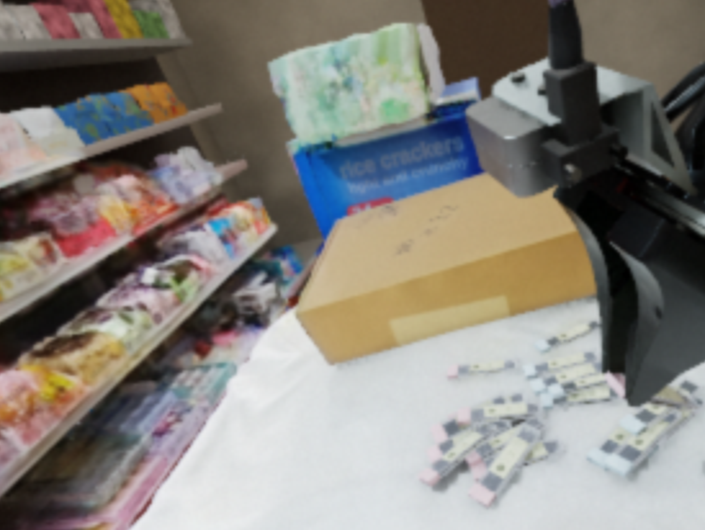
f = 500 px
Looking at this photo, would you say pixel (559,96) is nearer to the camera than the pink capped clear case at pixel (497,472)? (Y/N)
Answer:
Y
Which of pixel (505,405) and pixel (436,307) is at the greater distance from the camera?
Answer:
pixel (436,307)
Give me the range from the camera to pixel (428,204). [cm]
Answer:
72.1
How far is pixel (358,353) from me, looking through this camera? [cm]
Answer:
61.9
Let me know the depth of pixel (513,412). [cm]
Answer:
38.8
